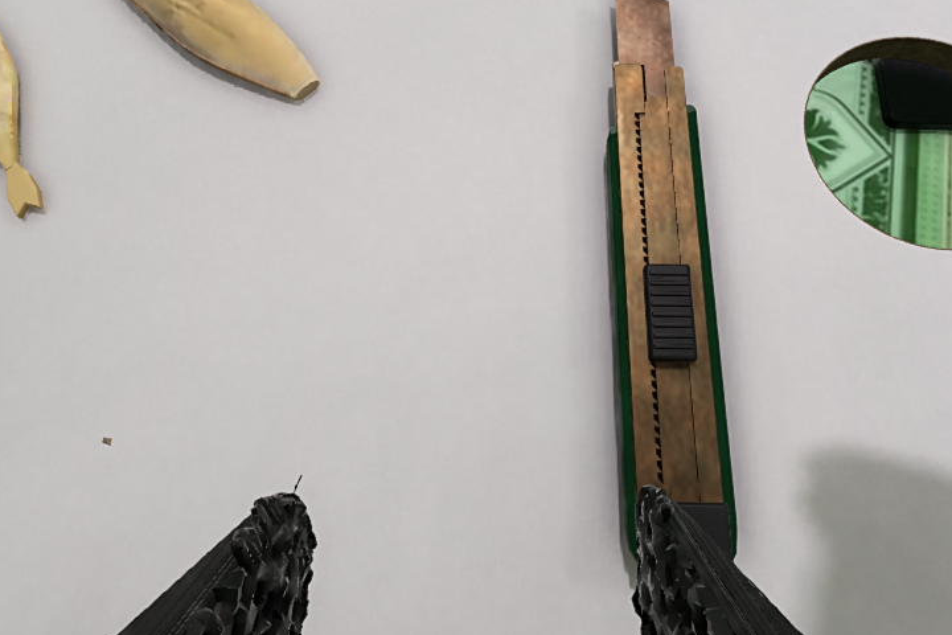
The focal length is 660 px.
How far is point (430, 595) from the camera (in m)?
0.173
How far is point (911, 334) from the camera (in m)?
0.193
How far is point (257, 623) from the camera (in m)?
0.081
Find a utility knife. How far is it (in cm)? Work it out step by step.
Position in the image: (657, 343)
Opposite edges: (612, 275), (711, 266)
Size in pixels = sqrt((711 - 612)^2 + (275 - 266)^2) = 99 px
Actual size: about 2.9 cm
Distance from the camera = focal length * actual size / size in pixels = 660 * 2.9 / 99 = 19.3 cm
